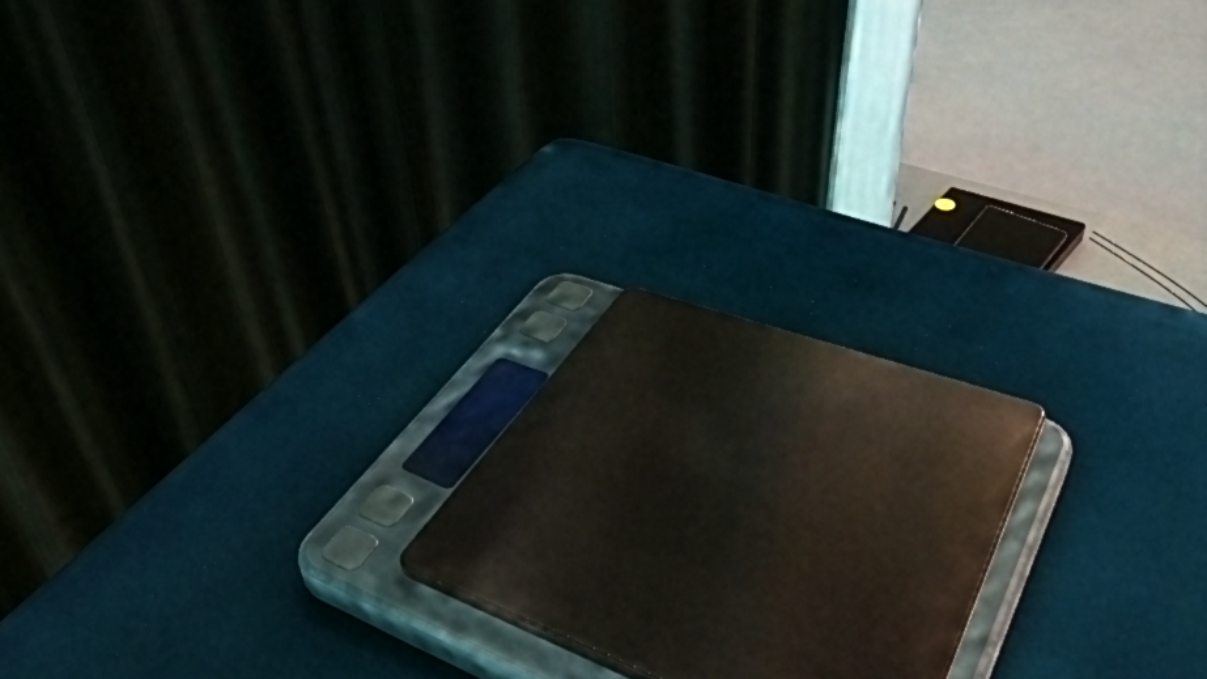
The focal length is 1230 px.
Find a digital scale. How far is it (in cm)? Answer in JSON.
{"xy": [729, 619], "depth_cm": 21.5}
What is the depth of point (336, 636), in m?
0.240
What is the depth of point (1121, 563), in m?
0.238
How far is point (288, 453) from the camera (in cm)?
27.9
